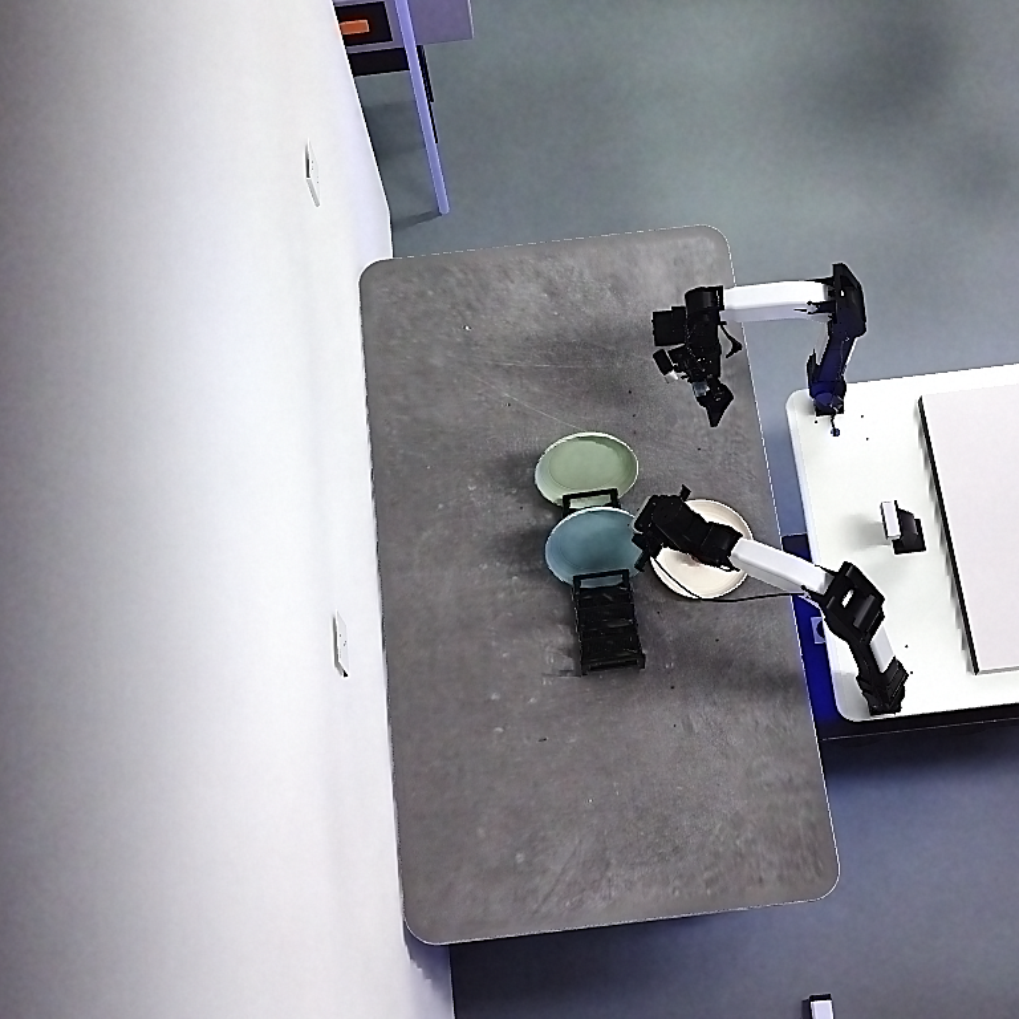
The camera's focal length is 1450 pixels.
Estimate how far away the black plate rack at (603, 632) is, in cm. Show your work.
True size ~ 17.9 cm
Opposite edges: (601, 571), (614, 668)
Size in pixels = sqrt((614 - 601)**2 + (668 - 571)**2) = 98 px
Depth = focal length * true size / size in pixels = 1450 * 17.9 / 98 = 264.8 cm
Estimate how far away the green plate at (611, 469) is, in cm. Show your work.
True size ~ 19.3 cm
Opposite edges: (534, 475), (636, 459)
Size in pixels = sqrt((636 - 534)**2 + (475 - 459)**2) = 103 px
Depth = focal length * true size / size in pixels = 1450 * 19.3 / 103 = 271.7 cm
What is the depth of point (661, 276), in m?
2.98
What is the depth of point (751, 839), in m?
2.57
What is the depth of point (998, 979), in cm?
318.2
